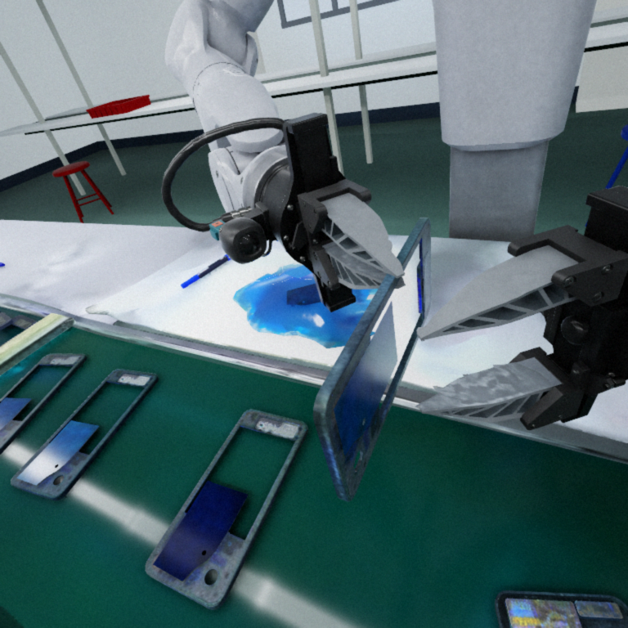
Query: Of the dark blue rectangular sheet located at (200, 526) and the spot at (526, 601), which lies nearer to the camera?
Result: the spot at (526, 601)
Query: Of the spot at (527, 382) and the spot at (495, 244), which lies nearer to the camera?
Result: the spot at (527, 382)
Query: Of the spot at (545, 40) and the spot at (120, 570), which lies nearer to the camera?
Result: the spot at (120, 570)
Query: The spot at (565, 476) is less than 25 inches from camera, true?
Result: yes
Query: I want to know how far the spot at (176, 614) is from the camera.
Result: about 11.2 inches
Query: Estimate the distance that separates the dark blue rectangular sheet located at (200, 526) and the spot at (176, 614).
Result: about 2.3 inches
